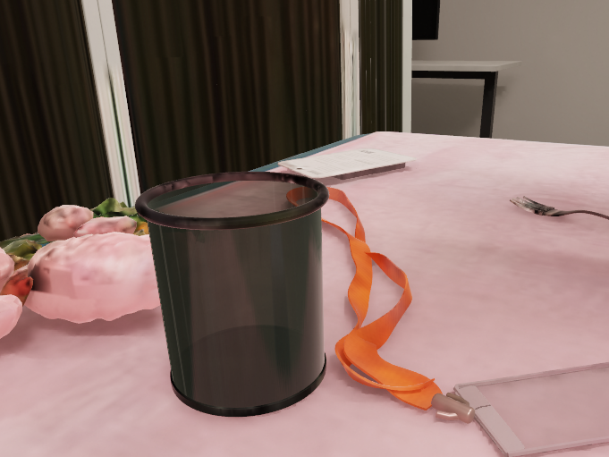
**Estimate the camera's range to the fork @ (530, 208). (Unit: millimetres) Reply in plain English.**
Its depth is about 558 millimetres.

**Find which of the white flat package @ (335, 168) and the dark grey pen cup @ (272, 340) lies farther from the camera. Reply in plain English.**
The white flat package is the more distant one.

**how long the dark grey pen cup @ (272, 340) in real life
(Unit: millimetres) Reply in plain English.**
Probably 130 millimetres.

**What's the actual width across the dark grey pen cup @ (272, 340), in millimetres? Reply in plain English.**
The dark grey pen cup @ (272, 340): about 78 millimetres.

